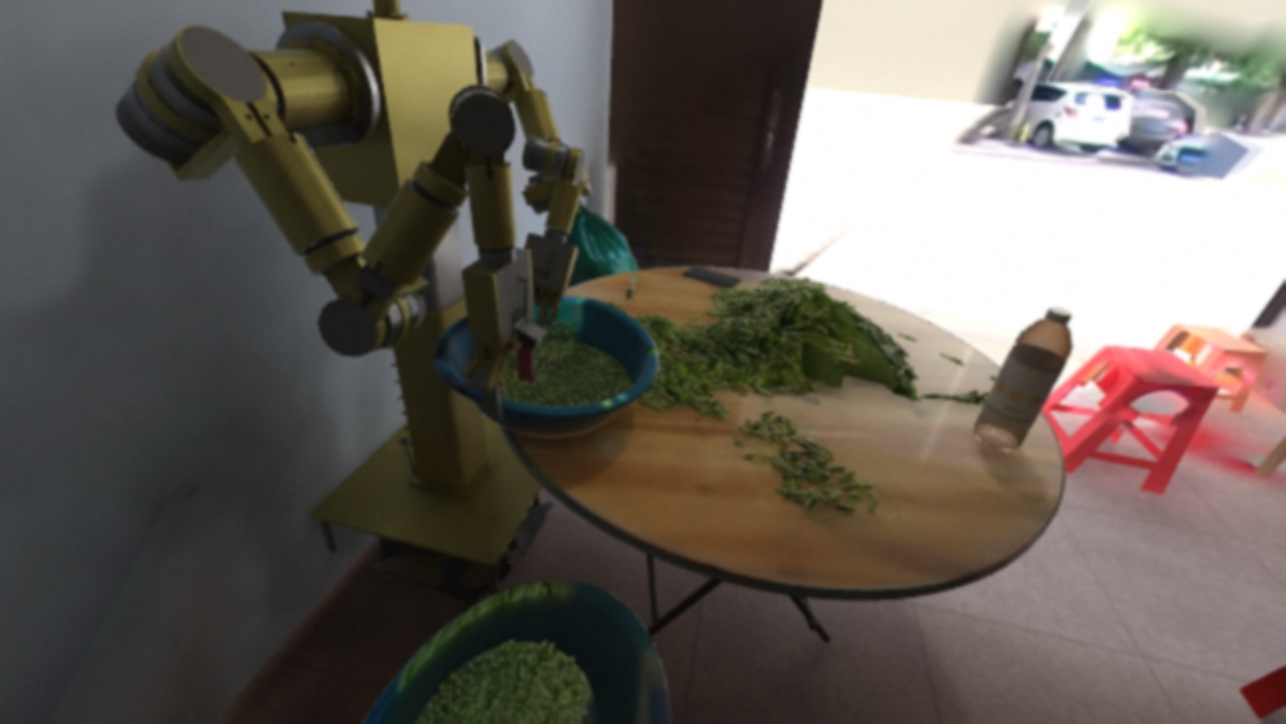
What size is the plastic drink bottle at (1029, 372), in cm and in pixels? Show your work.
Real size ≈ 27.0 cm
Edge pixels: (992, 447), (1062, 308)
Apparent size = √((1062 - 992)² + (447 - 308)²) = 156 px
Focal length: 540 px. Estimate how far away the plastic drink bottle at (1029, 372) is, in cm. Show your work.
Depth = focal length × real size / apparent size = 540 × 27.0 / 156 = 93.5 cm
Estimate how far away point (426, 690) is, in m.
0.761
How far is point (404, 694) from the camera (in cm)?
72.2
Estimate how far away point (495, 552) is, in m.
1.275
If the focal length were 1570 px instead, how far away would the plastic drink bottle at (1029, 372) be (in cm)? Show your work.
Depth = focal length × real size / apparent size = 1570 × 27.0 / 156 = 271.7 cm
